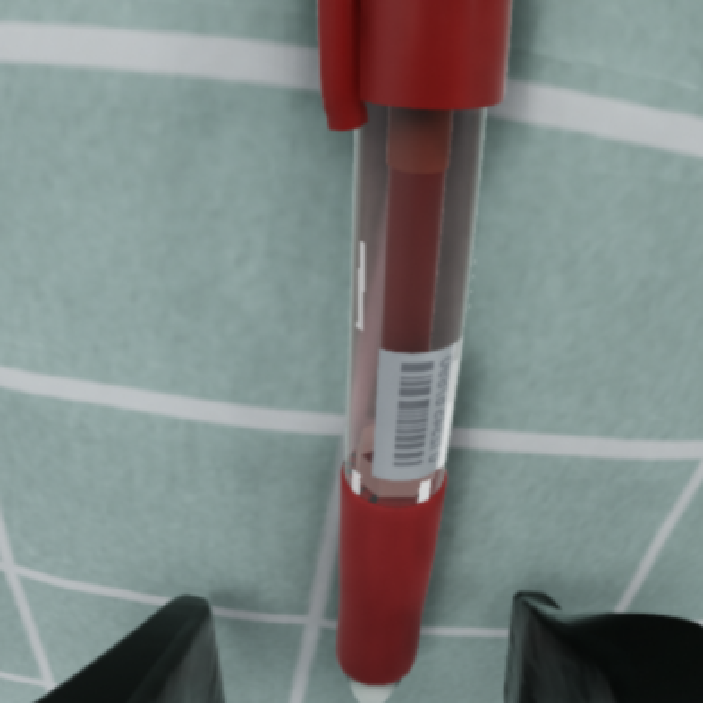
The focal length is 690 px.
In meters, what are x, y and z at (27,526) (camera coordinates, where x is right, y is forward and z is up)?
(-0.046, 0.089, -0.026)

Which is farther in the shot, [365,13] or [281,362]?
[281,362]

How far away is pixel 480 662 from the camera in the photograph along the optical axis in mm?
107

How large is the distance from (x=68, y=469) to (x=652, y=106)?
7.8 cm

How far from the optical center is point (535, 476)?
0.269ft

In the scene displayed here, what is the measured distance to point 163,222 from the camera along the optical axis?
0.063 m

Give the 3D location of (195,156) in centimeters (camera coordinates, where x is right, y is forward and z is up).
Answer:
(-1.4, 5.9, 1.7)

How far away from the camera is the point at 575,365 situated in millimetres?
73

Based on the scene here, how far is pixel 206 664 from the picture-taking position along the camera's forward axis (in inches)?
2.98

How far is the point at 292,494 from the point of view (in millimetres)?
83

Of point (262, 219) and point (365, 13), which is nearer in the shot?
point (365, 13)

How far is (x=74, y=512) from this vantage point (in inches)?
3.39

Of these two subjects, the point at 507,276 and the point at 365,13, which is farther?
the point at 507,276

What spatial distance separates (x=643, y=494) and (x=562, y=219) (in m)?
0.043

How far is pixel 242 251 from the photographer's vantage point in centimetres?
6.5

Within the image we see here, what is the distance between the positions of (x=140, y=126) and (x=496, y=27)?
32mm

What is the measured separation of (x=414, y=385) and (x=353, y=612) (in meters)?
0.036
